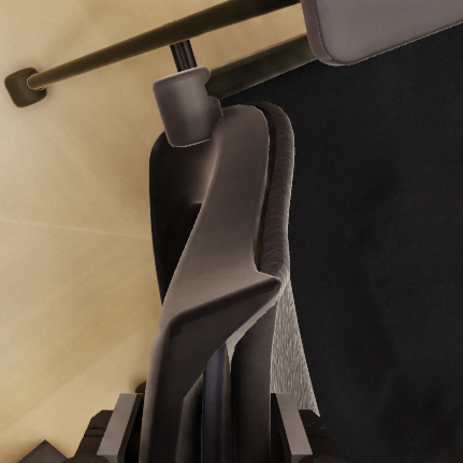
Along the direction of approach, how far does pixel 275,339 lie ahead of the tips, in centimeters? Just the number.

9.2

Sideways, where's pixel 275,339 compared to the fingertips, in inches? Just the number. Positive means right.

1.2

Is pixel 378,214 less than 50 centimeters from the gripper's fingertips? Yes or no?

yes

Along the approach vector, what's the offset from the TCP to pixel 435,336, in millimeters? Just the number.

368

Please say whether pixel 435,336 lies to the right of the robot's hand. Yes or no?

yes

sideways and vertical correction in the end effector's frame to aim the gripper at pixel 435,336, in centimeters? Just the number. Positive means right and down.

(21.0, 10.4)

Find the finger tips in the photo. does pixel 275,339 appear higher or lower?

higher

